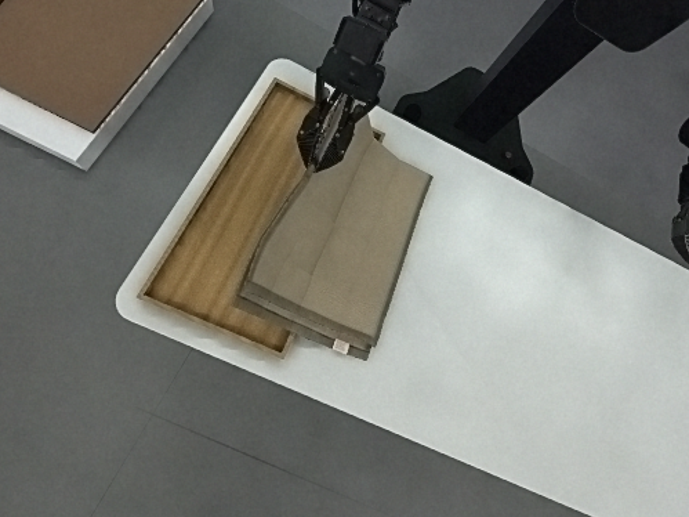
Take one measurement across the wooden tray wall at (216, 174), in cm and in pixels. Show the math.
Physical size ≈ 48.7 cm
Endpoints: (139, 299), (277, 78)
Apparent size = sqrt((277 - 139)^2 + (299 - 78)^2) = 261 px
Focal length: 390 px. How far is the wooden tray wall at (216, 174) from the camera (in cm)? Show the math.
Depth = focal length * physical size / apparent size = 390 * 48.7 / 261 = 72.8 cm
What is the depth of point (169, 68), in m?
1.599
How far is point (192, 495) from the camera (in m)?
1.232
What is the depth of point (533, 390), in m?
0.786
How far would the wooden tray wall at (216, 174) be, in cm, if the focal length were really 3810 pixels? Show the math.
Depth = focal length * physical size / apparent size = 3810 * 48.7 / 261 = 710.9 cm
